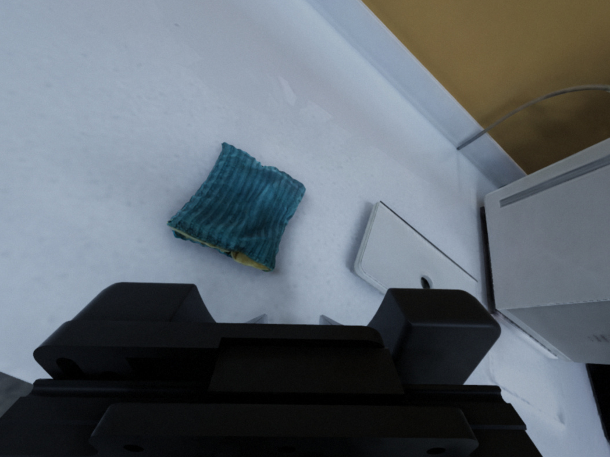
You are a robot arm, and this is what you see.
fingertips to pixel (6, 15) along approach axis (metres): 0.129
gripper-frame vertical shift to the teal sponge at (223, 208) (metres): 0.058 up
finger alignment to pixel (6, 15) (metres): 0.216 left, 0.183 up
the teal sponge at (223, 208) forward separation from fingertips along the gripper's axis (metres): 0.058
